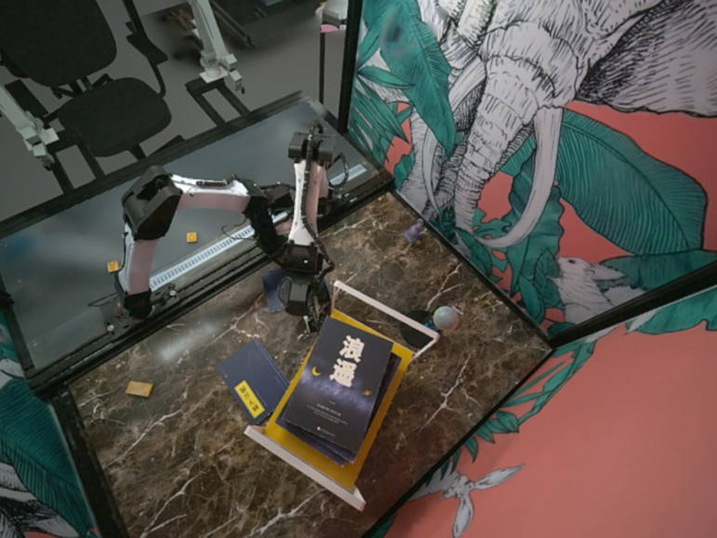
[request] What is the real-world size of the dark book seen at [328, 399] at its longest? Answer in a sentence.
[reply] At full length, the dark book seen at [328, 399] measures close to 20.9 cm.
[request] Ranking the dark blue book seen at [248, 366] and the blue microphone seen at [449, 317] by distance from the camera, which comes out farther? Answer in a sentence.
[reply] In this photo, of the dark blue book seen at [248, 366] and the blue microphone seen at [449, 317], the more distant one is the dark blue book.
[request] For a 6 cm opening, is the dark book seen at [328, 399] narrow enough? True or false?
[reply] False.
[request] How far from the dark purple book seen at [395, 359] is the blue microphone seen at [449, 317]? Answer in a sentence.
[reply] The blue microphone seen at [449, 317] and the dark purple book seen at [395, 359] are 15.1 cm apart.
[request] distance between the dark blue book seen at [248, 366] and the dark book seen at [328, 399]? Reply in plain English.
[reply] Straight-line distance, the dark blue book seen at [248, 366] to the dark book seen at [328, 399]: 34.8 cm.
